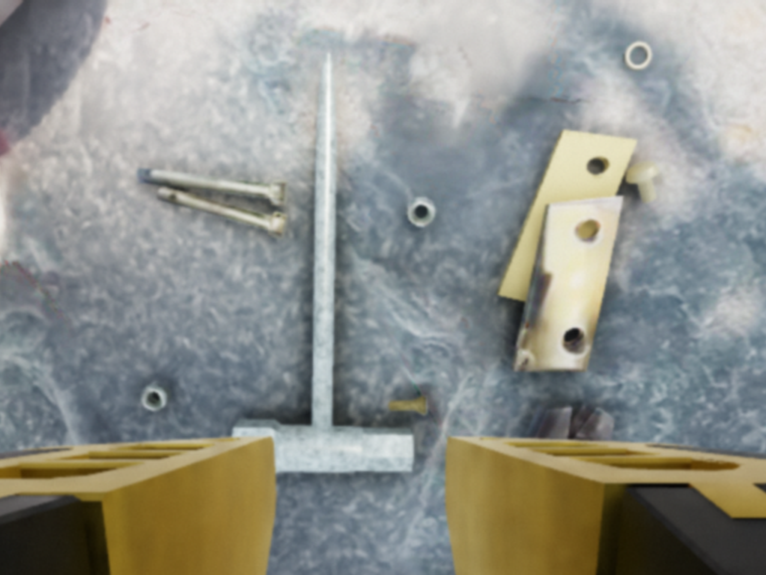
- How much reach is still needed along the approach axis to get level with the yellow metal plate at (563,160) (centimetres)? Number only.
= 10.7
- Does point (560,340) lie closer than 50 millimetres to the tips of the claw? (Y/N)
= N.
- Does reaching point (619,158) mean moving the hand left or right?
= right
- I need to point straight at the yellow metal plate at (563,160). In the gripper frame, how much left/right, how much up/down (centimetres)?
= 7.4 to the right, 6.4 up
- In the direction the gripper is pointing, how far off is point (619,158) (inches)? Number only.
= 4.2
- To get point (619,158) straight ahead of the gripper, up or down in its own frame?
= up
